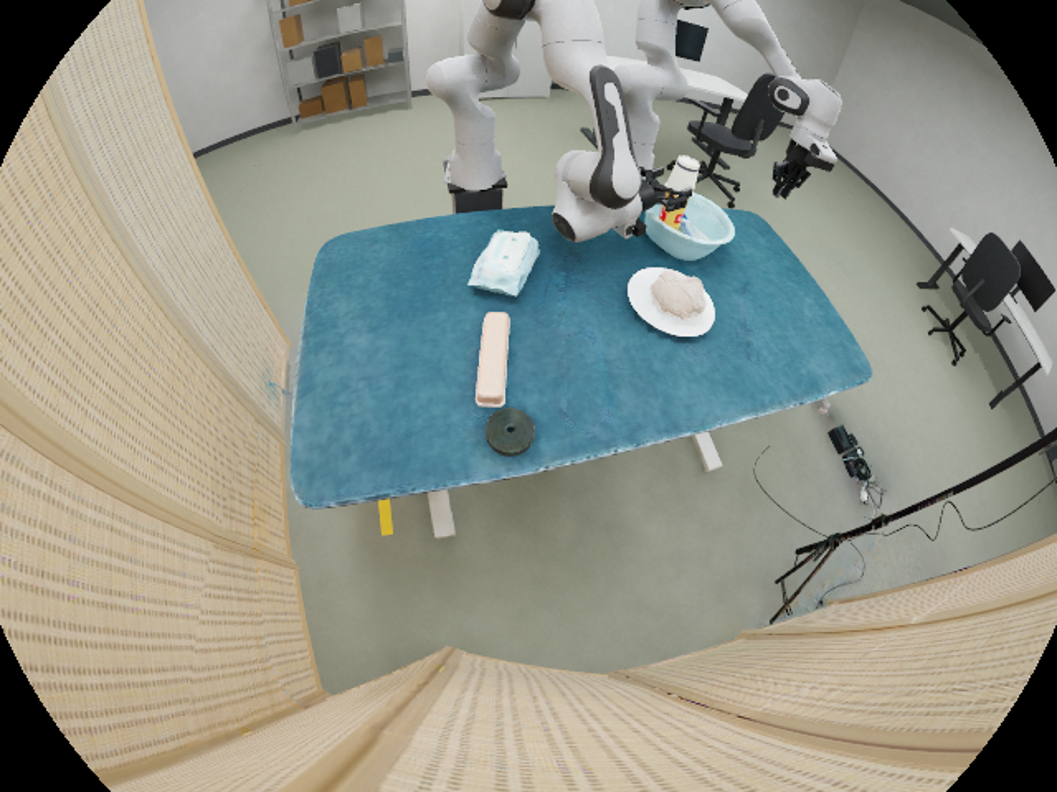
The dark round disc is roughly 0.079 m across.
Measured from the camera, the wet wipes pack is 0.764 m away.
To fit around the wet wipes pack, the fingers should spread 0.104 m.
